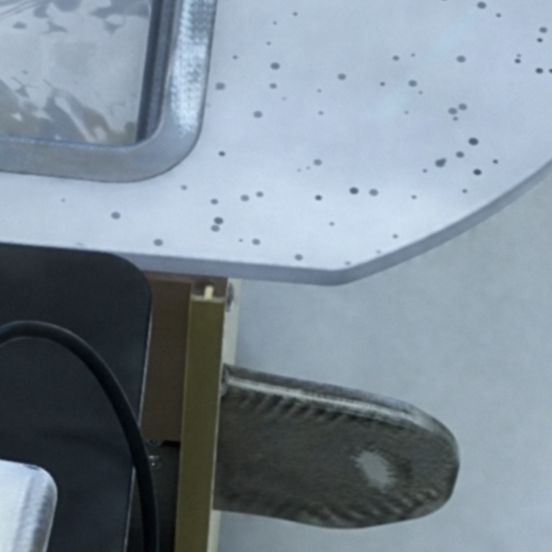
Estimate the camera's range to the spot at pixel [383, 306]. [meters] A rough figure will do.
About 2.1 m

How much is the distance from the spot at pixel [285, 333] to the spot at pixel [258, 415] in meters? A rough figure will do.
About 0.6 m

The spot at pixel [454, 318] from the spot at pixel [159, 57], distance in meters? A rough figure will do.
About 0.6 m

